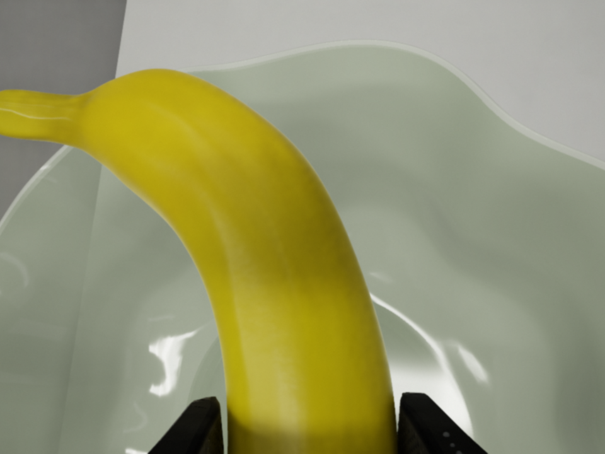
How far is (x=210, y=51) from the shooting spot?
0.734 ft

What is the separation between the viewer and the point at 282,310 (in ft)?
0.354

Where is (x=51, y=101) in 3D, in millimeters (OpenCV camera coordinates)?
(-59, -30, 134)

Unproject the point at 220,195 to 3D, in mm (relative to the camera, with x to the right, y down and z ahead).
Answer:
(-16, -6, 114)

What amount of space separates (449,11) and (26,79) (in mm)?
149

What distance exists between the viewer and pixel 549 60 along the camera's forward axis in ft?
0.572

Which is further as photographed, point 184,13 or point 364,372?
point 184,13

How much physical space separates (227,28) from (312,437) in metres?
0.168

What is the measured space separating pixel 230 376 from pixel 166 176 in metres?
0.042

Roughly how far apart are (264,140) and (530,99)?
0.316ft

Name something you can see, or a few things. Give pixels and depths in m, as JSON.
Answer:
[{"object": "yellow banana", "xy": [253, 202], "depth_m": 0.113}]

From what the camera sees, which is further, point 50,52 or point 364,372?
point 50,52

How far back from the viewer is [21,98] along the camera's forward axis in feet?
0.441

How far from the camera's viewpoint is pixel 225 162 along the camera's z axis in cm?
11.5

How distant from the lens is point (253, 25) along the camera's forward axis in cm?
21.8

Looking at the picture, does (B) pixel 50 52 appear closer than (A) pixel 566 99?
No

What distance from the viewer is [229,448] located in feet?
0.362

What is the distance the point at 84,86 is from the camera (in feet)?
0.756
